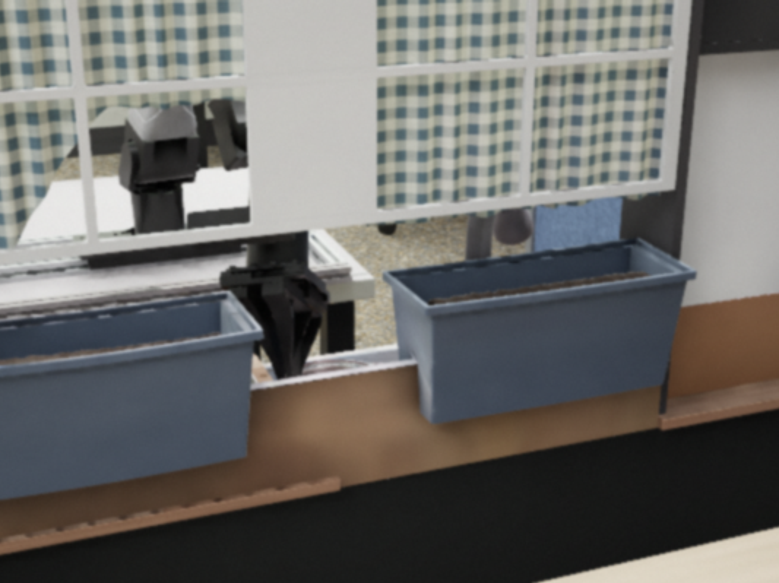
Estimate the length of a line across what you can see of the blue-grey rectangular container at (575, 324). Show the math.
Physical span ~ 25.2 cm
Edge pixels: (397, 349), (679, 311)
Apparent span = sqrt((679 - 397)**2 + (349 - 311)**2) = 285 px
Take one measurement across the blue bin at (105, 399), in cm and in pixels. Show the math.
Physical span ~ 14.0 cm
Edge pixels: (84, 310), (105, 483)
Apparent span = sqrt((105 - 84)**2 + (483 - 310)**2) = 174 px
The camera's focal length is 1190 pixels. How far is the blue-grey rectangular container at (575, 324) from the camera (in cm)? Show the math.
Depth = focal length * physical span / apparent span = 1190 * 25.2 / 285 = 105.2 cm
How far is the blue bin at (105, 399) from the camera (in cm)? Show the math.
Depth = focal length * physical span / apparent span = 1190 * 14.0 / 174 = 95.7 cm
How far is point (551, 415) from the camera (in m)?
1.092
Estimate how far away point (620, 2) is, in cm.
99.9
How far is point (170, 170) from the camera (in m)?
1.359
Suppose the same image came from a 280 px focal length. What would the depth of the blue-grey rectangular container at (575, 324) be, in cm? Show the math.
Depth = focal length * physical span / apparent span = 280 * 25.2 / 285 = 24.8 cm
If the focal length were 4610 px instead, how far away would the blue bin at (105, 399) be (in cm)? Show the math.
Depth = focal length * physical span / apparent span = 4610 * 14.0 / 174 = 370.9 cm
